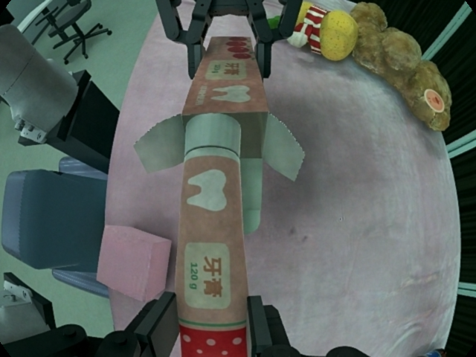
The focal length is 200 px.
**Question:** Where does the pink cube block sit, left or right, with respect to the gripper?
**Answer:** Left, no doubt.

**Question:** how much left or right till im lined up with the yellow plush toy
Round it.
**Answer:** Best guess: 6 inches to the right.

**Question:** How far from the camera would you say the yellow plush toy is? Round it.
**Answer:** It's 10 inches away.

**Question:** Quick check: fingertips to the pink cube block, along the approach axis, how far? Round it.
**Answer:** Close to 4 inches.

